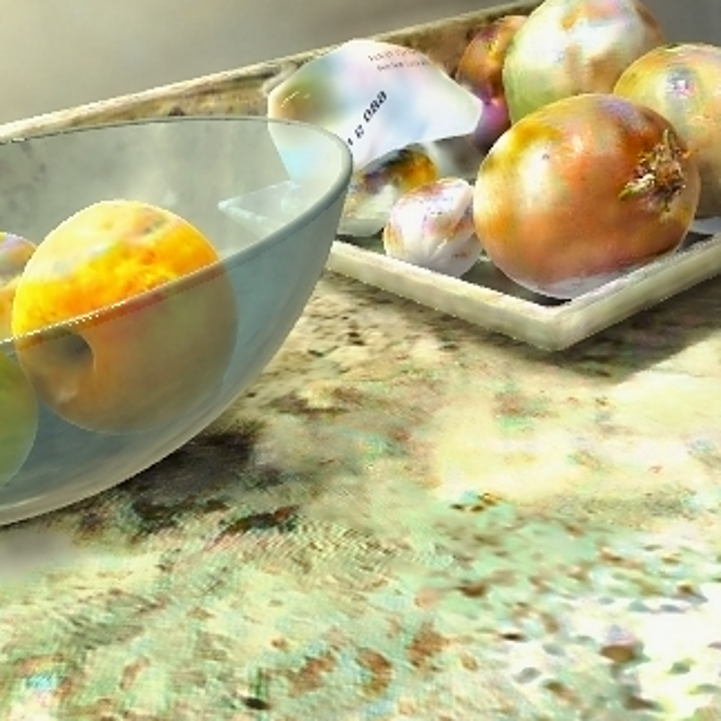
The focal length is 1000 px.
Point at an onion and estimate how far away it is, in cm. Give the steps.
Position in the image: (621, 199)
Edge pixels: (480, 239), (687, 144)
Span in pixels = √((687 - 480)² + (239 - 144)²) = 228 px
Actual span ≈ 9.5 cm
Distance = focal length · actual span / span in pixels = 1000 · 9.5 / 228 = 41.7 cm
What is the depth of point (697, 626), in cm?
26.9
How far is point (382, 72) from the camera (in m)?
0.551
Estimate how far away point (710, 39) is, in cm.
86.9
